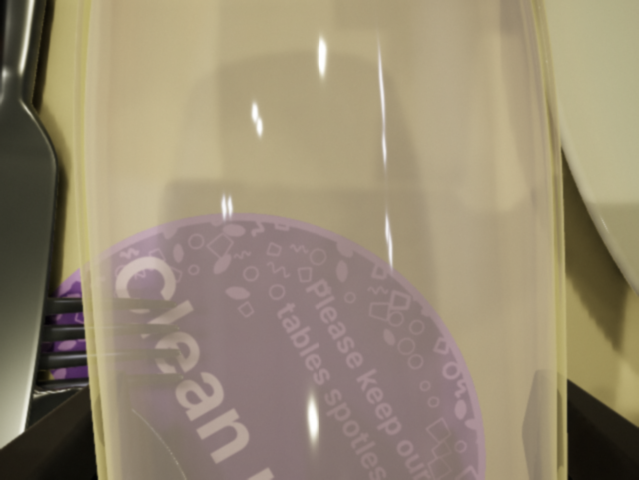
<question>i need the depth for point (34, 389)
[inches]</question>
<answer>6.7 in</answer>
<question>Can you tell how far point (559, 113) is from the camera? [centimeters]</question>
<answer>15.5 cm</answer>
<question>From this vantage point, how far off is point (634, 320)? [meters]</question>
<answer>0.181 m</answer>
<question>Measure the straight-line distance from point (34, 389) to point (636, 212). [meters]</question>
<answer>0.146 m</answer>
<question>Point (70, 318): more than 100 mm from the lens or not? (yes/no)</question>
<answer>yes</answer>
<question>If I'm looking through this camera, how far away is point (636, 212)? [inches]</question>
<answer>6.2 in</answer>
